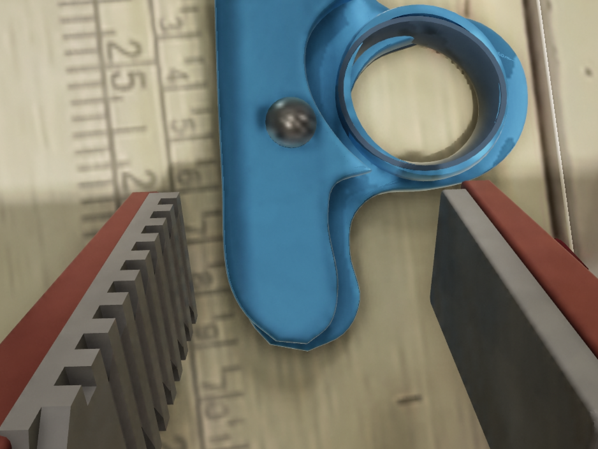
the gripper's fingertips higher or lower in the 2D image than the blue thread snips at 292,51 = lower
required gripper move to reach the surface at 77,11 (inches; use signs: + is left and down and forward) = [1.7, -1.1, 1.7]
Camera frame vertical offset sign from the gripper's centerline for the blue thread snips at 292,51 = up
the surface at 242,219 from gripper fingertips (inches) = 0.7
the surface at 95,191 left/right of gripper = left
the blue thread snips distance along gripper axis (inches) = 1.2
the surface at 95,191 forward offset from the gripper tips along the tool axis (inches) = 1.0
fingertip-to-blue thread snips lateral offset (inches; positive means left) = 0.1
